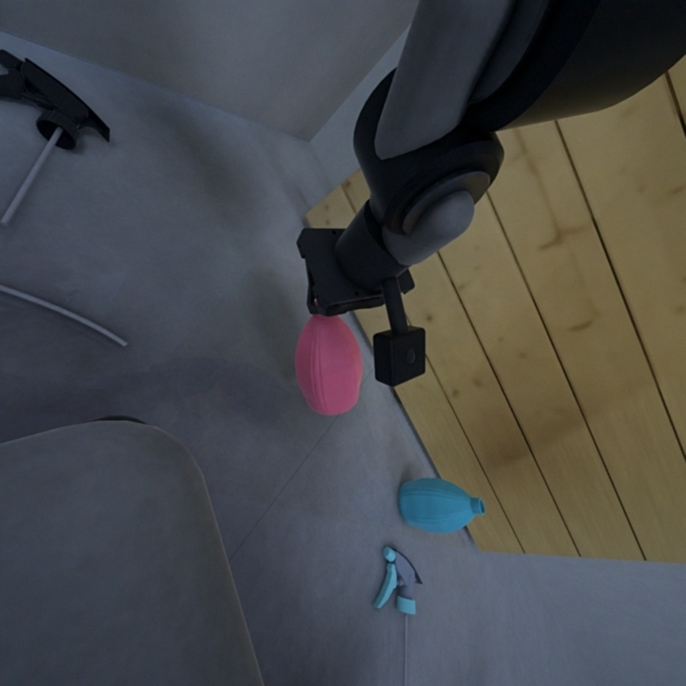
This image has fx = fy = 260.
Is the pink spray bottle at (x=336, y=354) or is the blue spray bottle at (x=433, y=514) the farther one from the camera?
blue spray bottle
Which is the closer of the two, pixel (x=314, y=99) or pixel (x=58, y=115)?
pixel (x=58, y=115)
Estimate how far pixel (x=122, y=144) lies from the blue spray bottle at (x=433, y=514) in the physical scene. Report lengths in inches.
27.6
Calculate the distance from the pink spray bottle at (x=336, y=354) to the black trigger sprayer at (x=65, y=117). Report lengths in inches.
14.3
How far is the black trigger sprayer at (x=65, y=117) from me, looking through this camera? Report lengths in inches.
10.2
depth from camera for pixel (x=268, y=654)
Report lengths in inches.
10.4
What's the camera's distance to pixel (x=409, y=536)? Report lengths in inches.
19.3
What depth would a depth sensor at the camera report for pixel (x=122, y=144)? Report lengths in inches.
12.7
